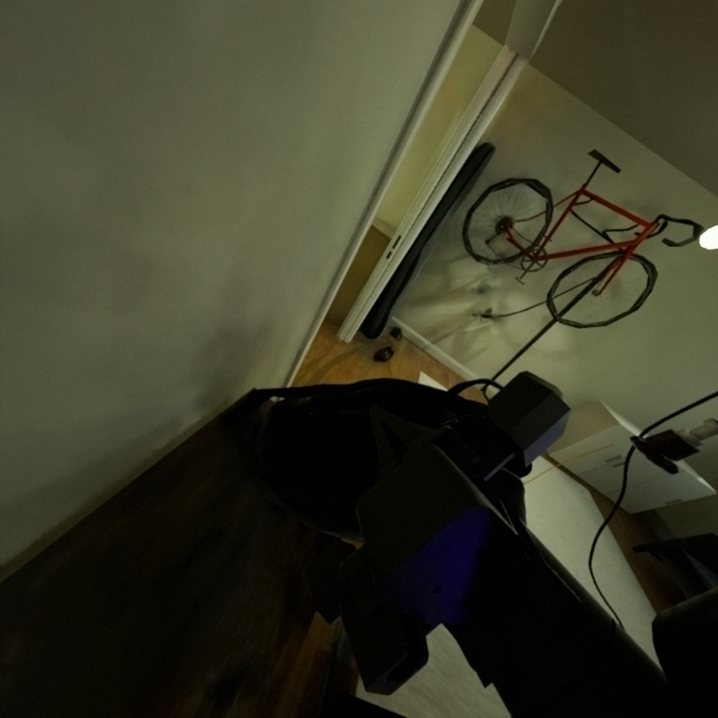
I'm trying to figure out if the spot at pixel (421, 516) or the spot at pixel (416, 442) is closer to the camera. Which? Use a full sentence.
The spot at pixel (421, 516) and the spot at pixel (416, 442) differ in depth, and the closer of them is the spot at pixel (421, 516).
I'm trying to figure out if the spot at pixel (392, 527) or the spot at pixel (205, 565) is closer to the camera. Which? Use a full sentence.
The spot at pixel (392, 527) and the spot at pixel (205, 565) differ in depth, and the closer of them is the spot at pixel (392, 527).
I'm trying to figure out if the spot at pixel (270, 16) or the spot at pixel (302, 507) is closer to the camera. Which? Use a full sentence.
The spot at pixel (270, 16) and the spot at pixel (302, 507) differ in depth, and the closer of them is the spot at pixel (270, 16).
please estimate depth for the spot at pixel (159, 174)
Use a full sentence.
The spot at pixel (159, 174) lies at roughly 16.7 centimetres from the camera.
